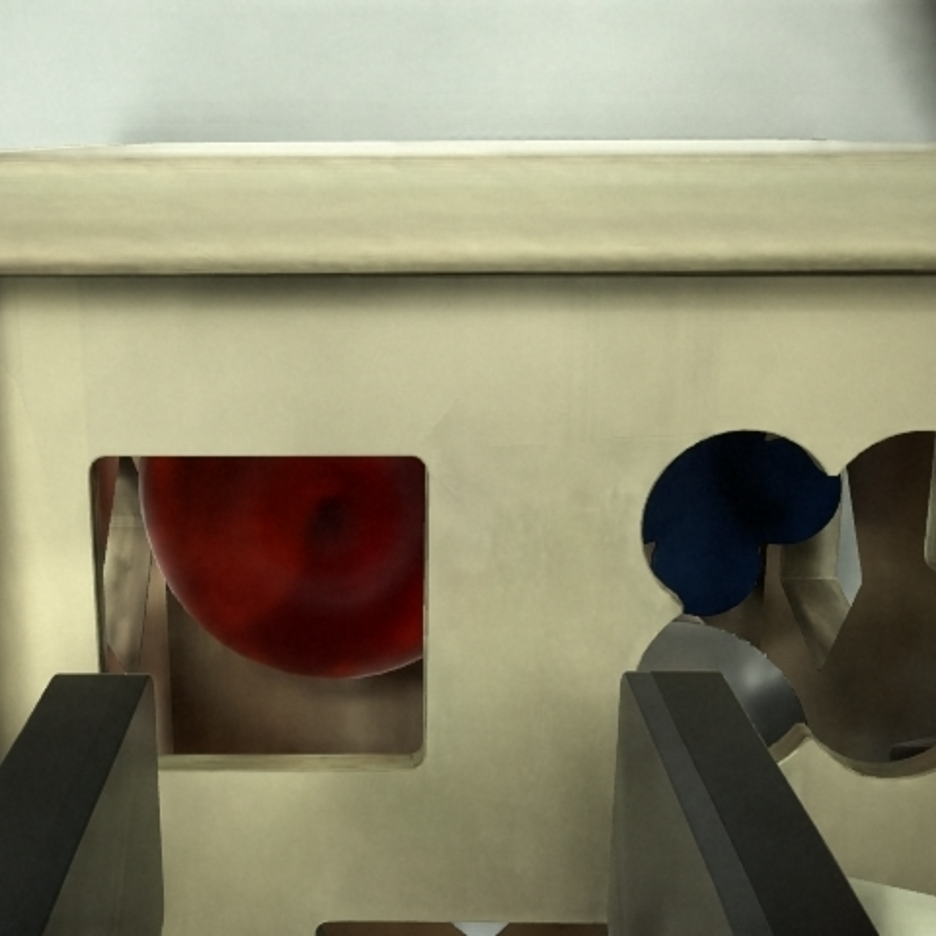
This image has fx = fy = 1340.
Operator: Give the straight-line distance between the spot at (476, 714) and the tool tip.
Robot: 0.04 metres
